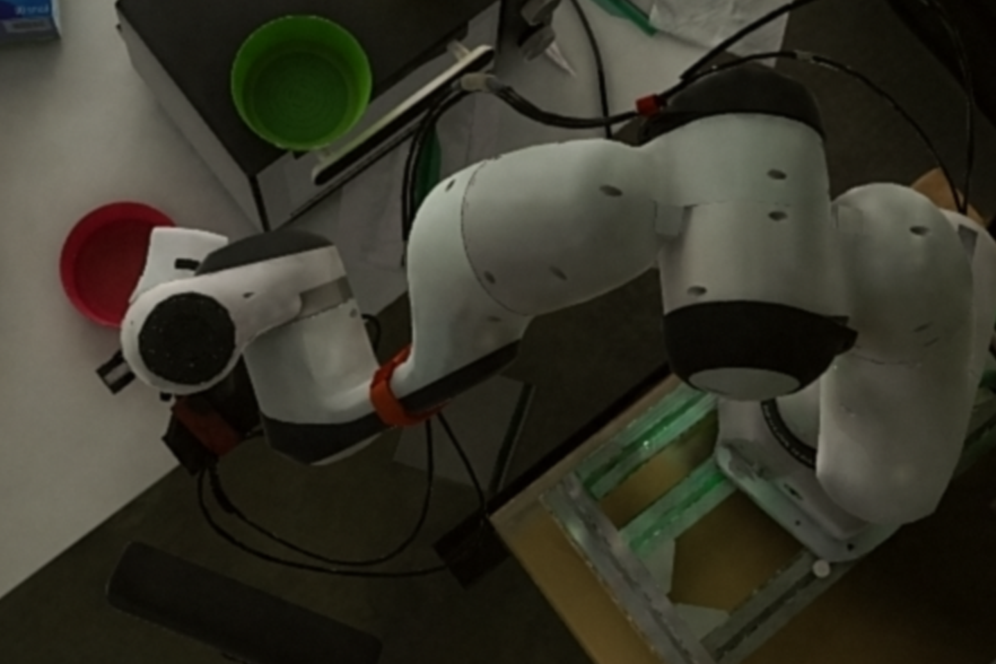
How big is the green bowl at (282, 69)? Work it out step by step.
True span ≈ 12.0 cm
Edges: (253, 34), (349, 130)
Span in the image = √((349 - 253)² + (130 - 34)²) = 136 px
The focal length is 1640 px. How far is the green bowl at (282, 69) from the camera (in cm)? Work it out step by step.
Depth = focal length × true span / span in the image = 1640 × 12.0 / 136 = 144.7 cm
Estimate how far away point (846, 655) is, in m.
1.60
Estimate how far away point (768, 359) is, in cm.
99.0
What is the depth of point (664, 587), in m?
1.57
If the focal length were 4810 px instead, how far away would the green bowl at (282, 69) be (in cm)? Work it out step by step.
Depth = focal length × true span / span in the image = 4810 × 12.0 / 136 = 424.4 cm
